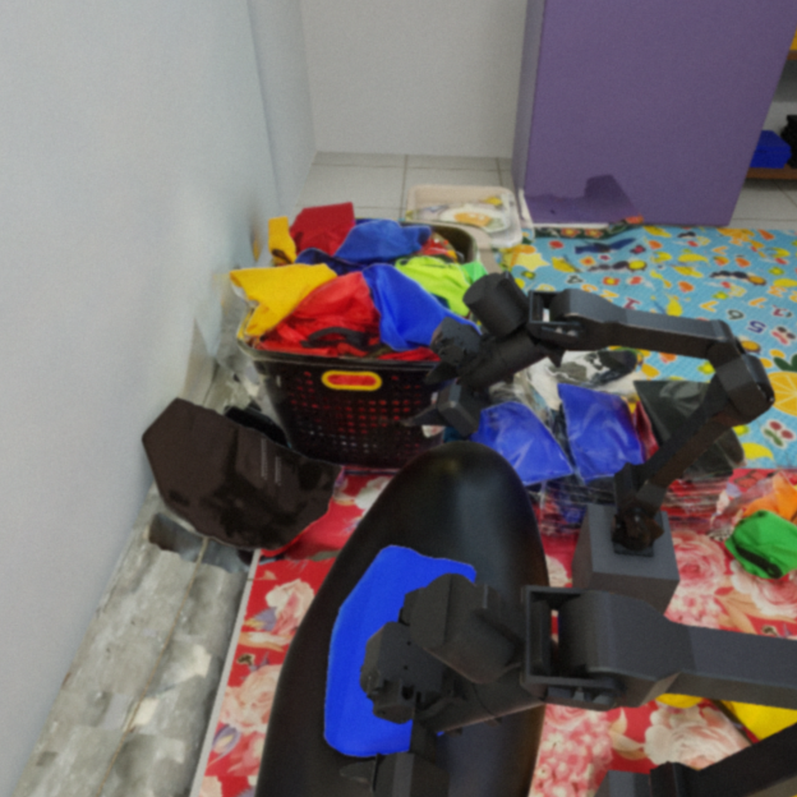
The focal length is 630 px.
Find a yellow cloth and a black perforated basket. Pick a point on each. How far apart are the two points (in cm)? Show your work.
Yellow cloth: pixel (276, 296), depth: about 115.5 cm
Black perforated basket: pixel (410, 368), depth: about 115.0 cm
Difference across the image: about 27.8 cm
Depth difference = 115.5 - 115.0 = 0.5 cm
Distance = sqrt(difference across the image^2 + depth difference^2) = sqrt(27.8^2 + 0.5^2) = 27.8 cm
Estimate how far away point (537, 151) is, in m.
2.163
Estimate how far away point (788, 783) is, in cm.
55.8
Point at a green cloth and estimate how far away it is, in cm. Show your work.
Location: (761, 552)
Edges: (753, 574), (793, 523)
Size in the image = sqrt((793 - 753)^2 + (574 - 523)^2) = 65 px
Actual size: about 12.9 cm
Depth = focal length * actual size / size in the image = 630 * 12.9 / 65 = 125.0 cm
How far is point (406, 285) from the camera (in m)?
1.219
